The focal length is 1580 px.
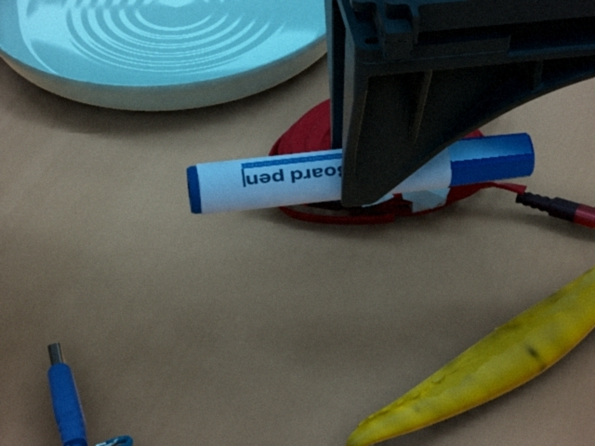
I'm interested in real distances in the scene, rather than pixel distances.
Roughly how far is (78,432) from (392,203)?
170 mm

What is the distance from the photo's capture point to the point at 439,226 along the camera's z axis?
63.4 centimetres

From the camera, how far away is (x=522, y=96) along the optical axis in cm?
52.9

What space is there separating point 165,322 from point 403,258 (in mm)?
97

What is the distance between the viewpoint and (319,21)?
0.735 m

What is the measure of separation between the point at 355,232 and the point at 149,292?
8.6 centimetres

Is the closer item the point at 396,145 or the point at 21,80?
the point at 396,145

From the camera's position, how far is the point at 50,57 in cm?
72.1

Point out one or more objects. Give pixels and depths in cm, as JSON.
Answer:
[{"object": "coiled blue usb cable", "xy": [74, 436], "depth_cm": 52.7}, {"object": "board pen", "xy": [218, 193], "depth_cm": 56.1}]

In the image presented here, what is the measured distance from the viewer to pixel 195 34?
73.1cm

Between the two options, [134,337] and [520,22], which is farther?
[134,337]

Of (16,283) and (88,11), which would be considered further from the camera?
(88,11)

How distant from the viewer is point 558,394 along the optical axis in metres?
0.564

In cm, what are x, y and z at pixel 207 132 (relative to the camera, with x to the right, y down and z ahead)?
(-3.9, -3.9, 68.5)

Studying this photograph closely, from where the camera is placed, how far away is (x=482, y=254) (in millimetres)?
620

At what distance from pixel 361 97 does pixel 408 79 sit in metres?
0.026

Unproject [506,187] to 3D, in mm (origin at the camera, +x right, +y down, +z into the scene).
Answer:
(83, -14, 628)

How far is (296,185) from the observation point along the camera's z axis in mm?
564
